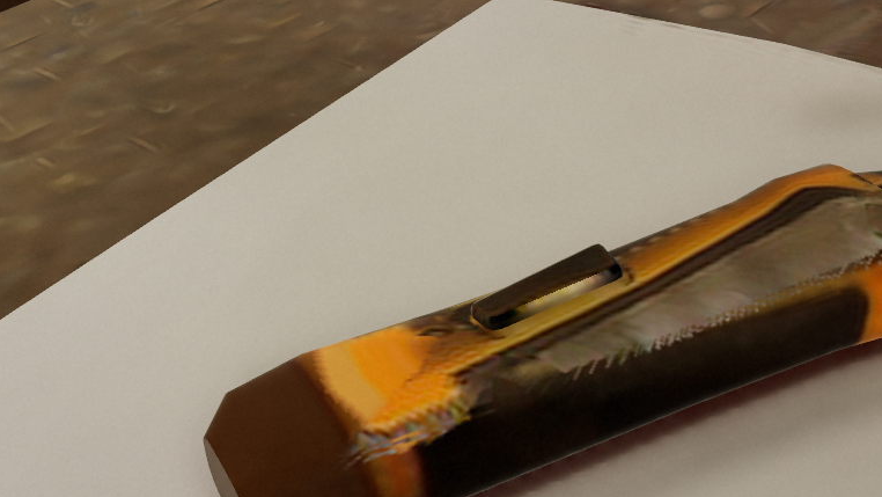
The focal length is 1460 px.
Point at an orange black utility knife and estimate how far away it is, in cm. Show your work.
Pixel: (793, 282)
Edges: (582, 249), (647, 423)
Size in pixels = sqrt((647 - 582)^2 + (423 - 249)^2) = 186 px
True size: about 3.4 cm
Distance = focal length * true size / size in pixels = 1460 * 3.4 / 186 = 26.7 cm
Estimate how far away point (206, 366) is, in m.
0.279
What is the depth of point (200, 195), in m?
0.338
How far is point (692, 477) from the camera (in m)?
0.240
